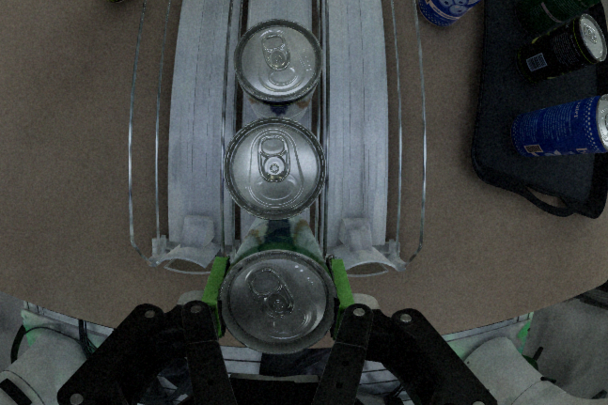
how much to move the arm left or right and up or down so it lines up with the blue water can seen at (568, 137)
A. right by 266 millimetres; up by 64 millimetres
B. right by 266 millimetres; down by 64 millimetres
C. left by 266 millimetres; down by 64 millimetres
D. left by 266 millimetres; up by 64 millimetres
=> A
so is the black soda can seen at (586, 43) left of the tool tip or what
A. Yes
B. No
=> B
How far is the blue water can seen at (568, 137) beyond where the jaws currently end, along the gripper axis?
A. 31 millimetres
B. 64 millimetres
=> B
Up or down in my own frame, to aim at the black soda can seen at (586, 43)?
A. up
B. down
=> A
